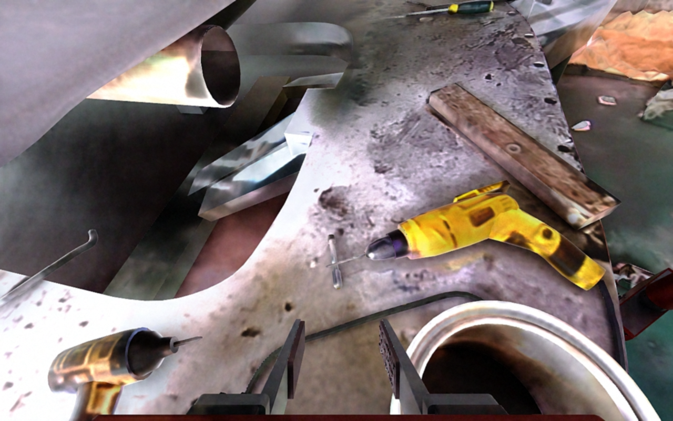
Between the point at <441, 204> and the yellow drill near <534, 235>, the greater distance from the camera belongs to the point at <441, 204>.
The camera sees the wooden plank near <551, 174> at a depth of 45.1 centimetres.
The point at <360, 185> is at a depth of 52.7 centimetres.
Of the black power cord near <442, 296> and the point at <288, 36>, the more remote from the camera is the point at <288, 36>.
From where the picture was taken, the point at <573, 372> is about 24.1 centimetres away.
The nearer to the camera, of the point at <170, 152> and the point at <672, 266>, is the point at <672, 266>.
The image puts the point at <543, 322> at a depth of 22.6 centimetres.
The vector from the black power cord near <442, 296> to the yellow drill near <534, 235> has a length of 14.4 centimetres.
